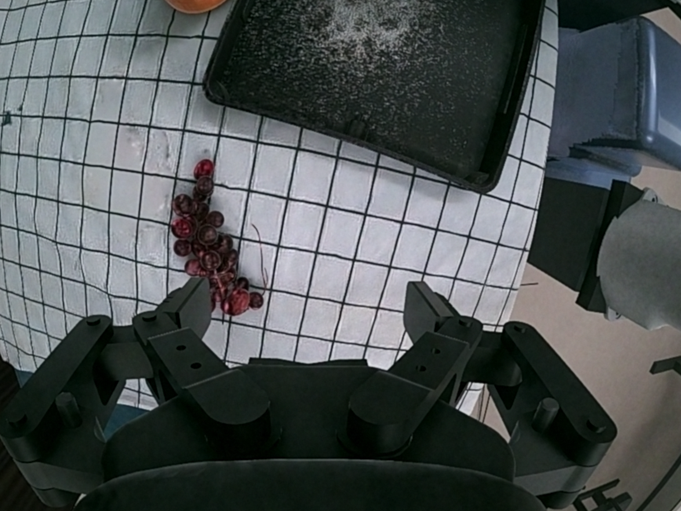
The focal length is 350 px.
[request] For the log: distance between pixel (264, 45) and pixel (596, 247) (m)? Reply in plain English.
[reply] Roughly 0.452 metres in a straight line.
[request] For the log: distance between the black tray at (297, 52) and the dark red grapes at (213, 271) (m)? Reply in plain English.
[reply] Roughly 0.218 metres in a straight line.
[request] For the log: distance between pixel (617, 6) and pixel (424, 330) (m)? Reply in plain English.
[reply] Roughly 0.705 metres in a straight line.
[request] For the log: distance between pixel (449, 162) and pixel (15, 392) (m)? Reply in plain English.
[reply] Roughly 1.060 metres in a straight line.
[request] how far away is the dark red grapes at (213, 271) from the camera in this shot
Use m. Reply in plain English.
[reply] 0.308 metres from the camera.
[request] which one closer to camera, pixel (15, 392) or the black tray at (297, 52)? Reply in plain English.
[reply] The closer one is the black tray at (297, 52).
